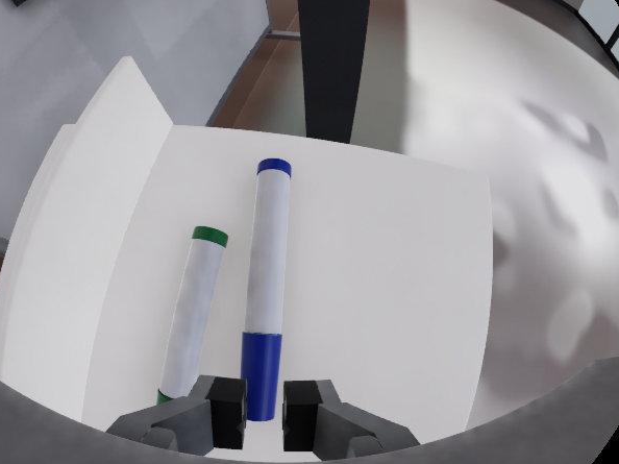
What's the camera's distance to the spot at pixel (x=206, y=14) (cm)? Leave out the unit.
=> 56.5
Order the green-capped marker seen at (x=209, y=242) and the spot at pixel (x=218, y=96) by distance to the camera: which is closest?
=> green-capped marker seen at (x=209, y=242)
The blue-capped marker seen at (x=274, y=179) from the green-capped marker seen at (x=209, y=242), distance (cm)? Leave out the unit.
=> 4.5
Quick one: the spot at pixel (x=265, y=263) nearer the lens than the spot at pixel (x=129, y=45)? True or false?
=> True.
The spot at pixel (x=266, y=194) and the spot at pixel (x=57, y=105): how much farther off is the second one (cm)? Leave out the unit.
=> 14.5
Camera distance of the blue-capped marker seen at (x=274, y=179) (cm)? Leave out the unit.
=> 13.7
